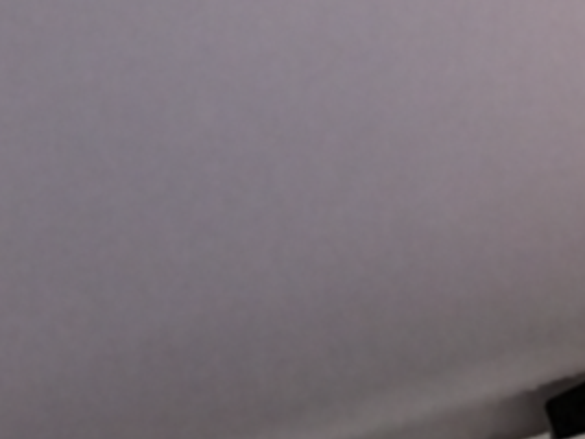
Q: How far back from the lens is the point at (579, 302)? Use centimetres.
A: 33.9
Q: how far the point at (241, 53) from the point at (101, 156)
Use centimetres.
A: 2.7
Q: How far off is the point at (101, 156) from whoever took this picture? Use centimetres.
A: 30.2
